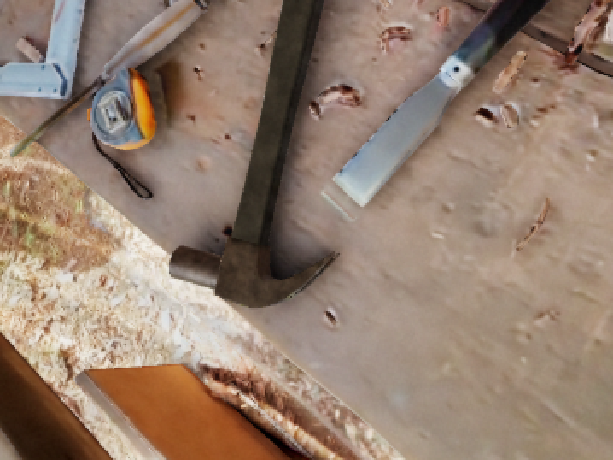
Seen from the camera, the silver steel try square @ <43, 82> lies at a depth of 0.48 m.
Seen from the camera, the orange wooden plank @ <186, 445> lies at a depth of 0.91 m.
Seen from the camera, the brown handled file @ <185, 7> lies at a depth of 0.42 m.
Seen from the camera, the tape measure @ <125, 100> lies at a depth of 0.42 m.
Seen from the camera, the surface at <139, 373> lies at a depth of 1.05 m.
Seen from the camera, the surface at <188, 5> lies at a depth of 0.42 m.
From the viewpoint of this photo, the surface at <24, 382> is 0.40 m away.
The surface at <434, 93> appears at a camera distance of 0.36 m.
